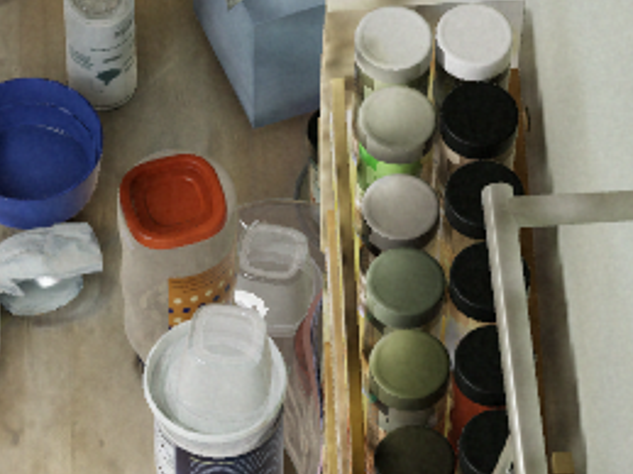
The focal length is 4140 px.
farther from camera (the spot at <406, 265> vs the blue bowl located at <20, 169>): the blue bowl located at <20, 169>
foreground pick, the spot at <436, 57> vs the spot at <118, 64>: the spot at <436, 57>
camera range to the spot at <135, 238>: 8.8 feet
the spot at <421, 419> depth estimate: 6.7 feet
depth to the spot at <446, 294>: 7.0 feet
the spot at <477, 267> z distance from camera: 6.8 feet
